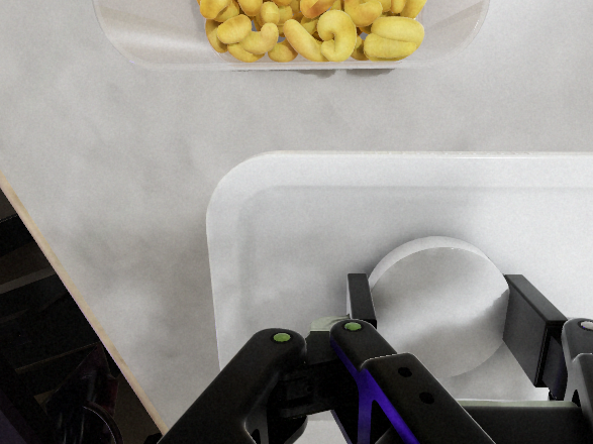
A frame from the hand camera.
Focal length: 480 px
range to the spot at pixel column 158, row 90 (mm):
368
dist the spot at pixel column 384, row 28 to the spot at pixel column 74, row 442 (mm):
489
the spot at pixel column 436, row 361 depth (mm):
162
